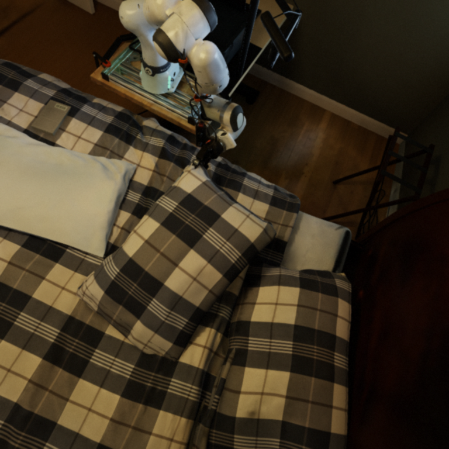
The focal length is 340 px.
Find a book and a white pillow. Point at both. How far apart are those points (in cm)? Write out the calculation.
Book: at (49, 114), depth ≈ 158.8 cm
White pillow: at (64, 211), depth ≈ 134.4 cm
Gap across the image ≈ 49.4 cm
Depth gap = 158.8 − 134.4 = 24.4 cm
Distance = √(gap across the image² + depth gap²) = √(49.4² + 24.4²) = 55.1 cm
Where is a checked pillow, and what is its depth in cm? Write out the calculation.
Location: (167, 265)
Edges: (120, 332), (234, 198)
Size in the image = √((234 − 120)² + (332 − 198)²) = 176 px
Actual size ≈ 63.9 cm
Distance from the camera = focal length × actual size / size in the image = 340 × 63.9 / 176 = 123.4 cm
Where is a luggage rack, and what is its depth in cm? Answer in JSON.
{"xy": [425, 169], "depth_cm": 179.6}
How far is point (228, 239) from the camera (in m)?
1.22
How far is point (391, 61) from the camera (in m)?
2.25
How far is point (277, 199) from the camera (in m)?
1.60
